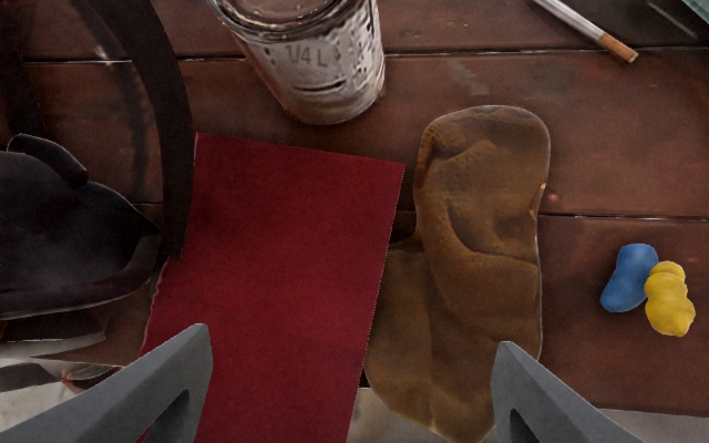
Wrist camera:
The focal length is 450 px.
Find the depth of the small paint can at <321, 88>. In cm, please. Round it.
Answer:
25
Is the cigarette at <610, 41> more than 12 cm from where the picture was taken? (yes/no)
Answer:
yes
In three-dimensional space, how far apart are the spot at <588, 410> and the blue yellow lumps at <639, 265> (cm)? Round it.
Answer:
20
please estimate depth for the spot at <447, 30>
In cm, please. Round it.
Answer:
31
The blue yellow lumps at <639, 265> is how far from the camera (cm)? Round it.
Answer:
24
